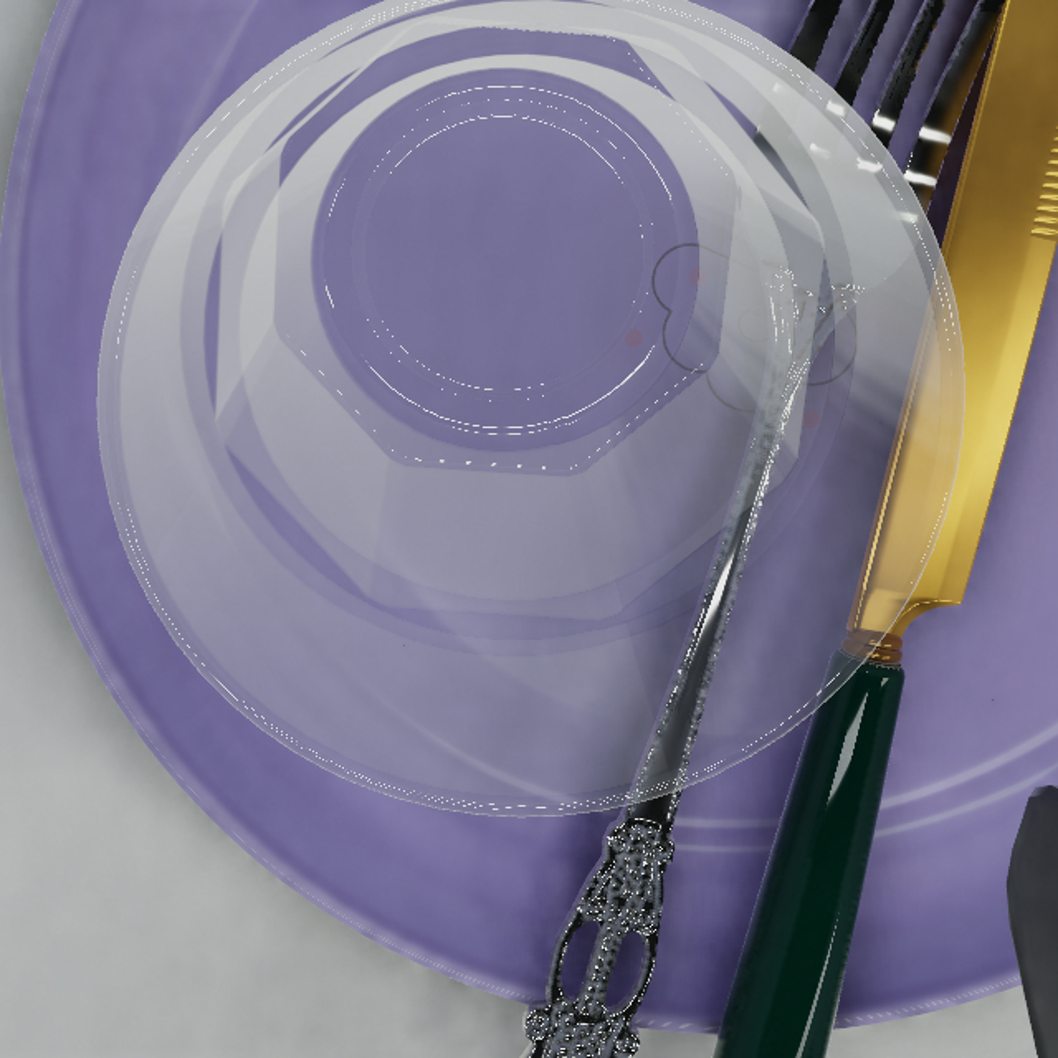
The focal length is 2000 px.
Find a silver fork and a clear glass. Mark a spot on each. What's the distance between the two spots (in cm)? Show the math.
Silver fork: at (556, 1030), depth ~ 28.1 cm
Clear glass: at (435, 247), depth ~ 26.8 cm
Offset in the image plane ~ 11.0 cm
Depth offset = 28.1 - 26.8 = 1.3 cm
Straight-line distance = sqrt(offset in the image plane**2 + depth offset**2) = sqrt(11.0**2 + 1.3**2) = 11.1 cm
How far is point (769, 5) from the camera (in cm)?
26.5
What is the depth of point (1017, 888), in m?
0.152
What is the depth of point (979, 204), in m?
0.260
